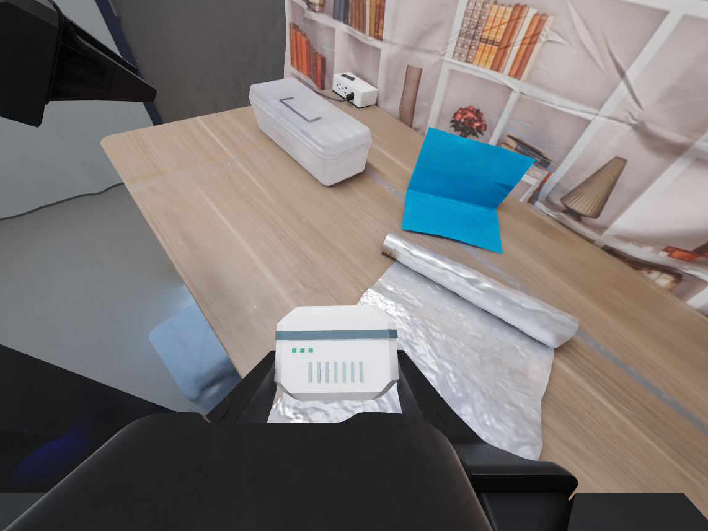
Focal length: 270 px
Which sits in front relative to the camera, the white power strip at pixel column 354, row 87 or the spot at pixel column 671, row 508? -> The spot at pixel column 671, row 508 is closest.
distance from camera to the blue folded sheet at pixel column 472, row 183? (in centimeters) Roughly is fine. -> I'd estimate 61 centimeters.
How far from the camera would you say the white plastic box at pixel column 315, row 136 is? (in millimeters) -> It's about 539 millimeters away.
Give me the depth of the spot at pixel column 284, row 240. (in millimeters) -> 510 millimeters or so.
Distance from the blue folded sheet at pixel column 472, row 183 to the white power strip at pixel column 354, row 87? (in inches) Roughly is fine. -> That's roughly 20 inches.
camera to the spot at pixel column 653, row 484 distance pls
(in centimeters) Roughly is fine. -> That's 35 centimeters.
